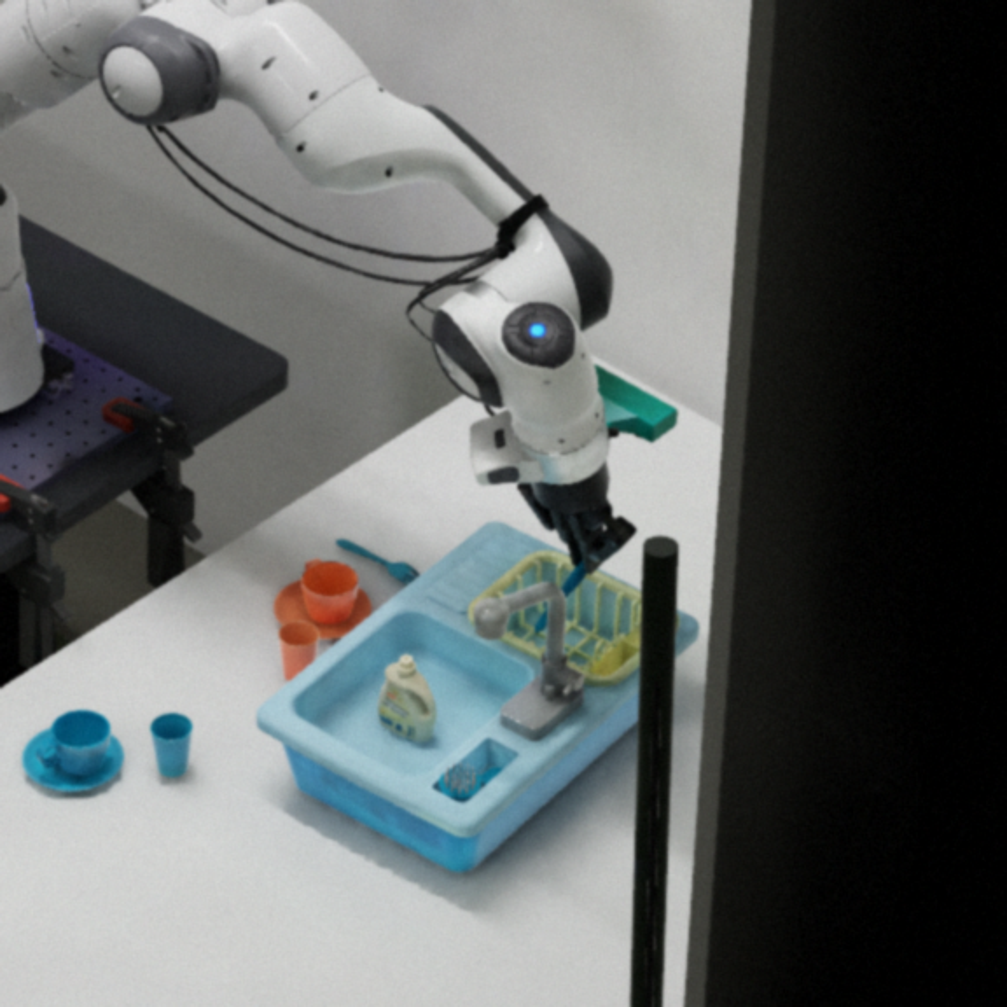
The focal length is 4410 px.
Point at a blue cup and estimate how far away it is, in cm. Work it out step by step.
Position in the image: (76, 738)
Edges: (66, 772), (82, 710)
Span in pixels = √((82 - 66)² + (772 - 710)²) = 64 px
Physical span ≈ 6.4 cm
Distance from the camera = focal length × physical span / span in pixels = 4410 × 6.4 / 64 = 441.0 cm
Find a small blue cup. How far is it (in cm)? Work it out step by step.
Position in the image: (166, 736)
Edges: (171, 713), (171, 777)
Span in pixels = 777 - 713 = 64 px
Physical span ≈ 6.3 cm
Distance from the camera = focal length × physical span / span in pixels = 4410 × 6.3 / 64 = 434.1 cm
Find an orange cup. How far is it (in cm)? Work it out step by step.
Position in the image: (319, 586)
Edges: (322, 622), (333, 561)
Span in pixels = √((333 - 322)² + (622 - 561)²) = 62 px
Physical span ≈ 6.6 cm
Distance from the camera = focal length × physical span / span in pixels = 4410 × 6.6 / 62 = 469.5 cm
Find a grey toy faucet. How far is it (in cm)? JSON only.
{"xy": [546, 701], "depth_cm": 425.9}
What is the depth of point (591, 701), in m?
4.286
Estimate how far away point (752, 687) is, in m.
2.917
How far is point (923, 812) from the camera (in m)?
2.833
